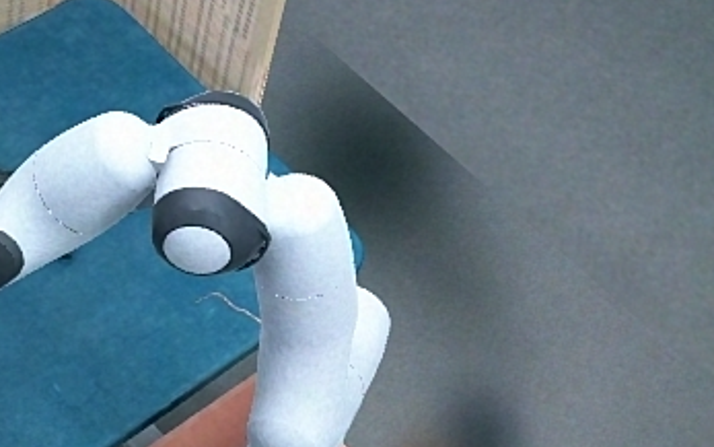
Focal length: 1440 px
Is the point at column 13, row 433 less than 4ft away from where the picture was taken?
no

Please tell me the depth of the point at column 11, row 400 as seen from the camera.
roughly 6.5ft

If I'm looking through this camera, how far away is the point at column 17, row 153?
roughly 7.4ft

Could you check if the point at column 223, row 104 is closer to the camera than 3ft?
no

Of the point at column 81, row 365 and the point at column 118, row 215, is the latter farther from the camera?
no

So how far away from us is the point at column 264, row 233 in this picture?
roughly 4.7ft

